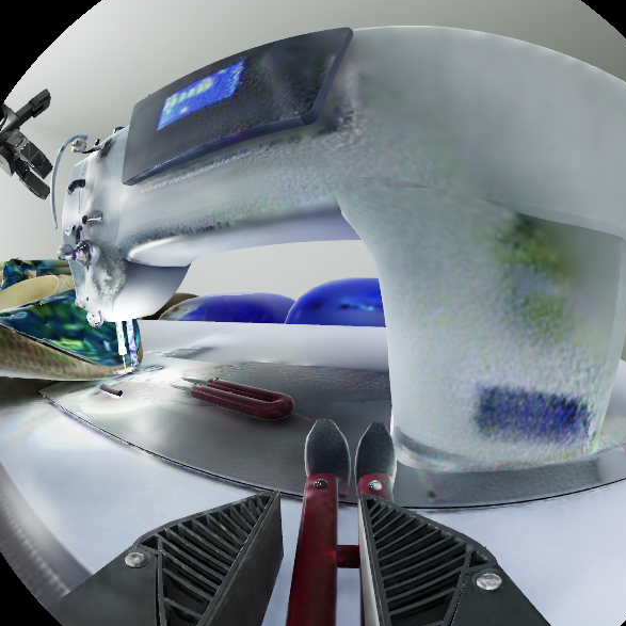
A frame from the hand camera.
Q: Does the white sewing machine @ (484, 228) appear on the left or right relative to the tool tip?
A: I'm going with right.
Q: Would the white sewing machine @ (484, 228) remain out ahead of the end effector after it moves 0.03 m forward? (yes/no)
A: no
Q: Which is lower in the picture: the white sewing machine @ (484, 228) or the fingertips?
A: The fingertips are lower in the picture.
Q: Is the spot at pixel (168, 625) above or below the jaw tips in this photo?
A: The spot at pixel (168, 625) appears below the jaw tips in the photo.
